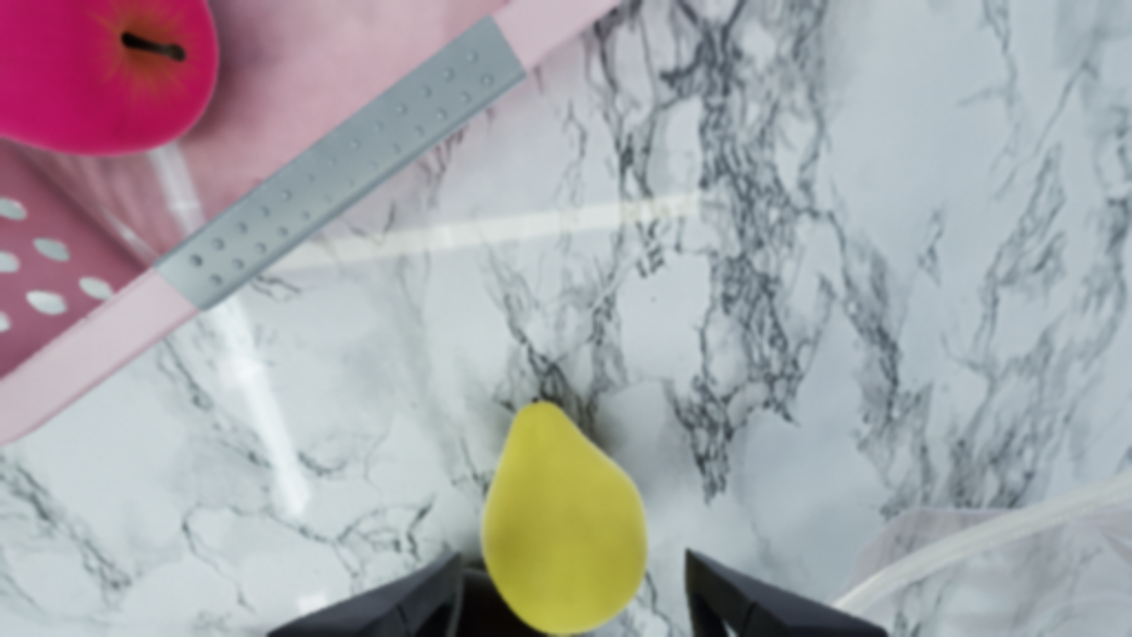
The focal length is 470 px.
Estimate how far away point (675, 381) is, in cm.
21.2
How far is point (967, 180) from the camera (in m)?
0.204
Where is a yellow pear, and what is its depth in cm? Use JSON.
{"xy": [562, 525], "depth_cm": 16.1}
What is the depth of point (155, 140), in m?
0.128
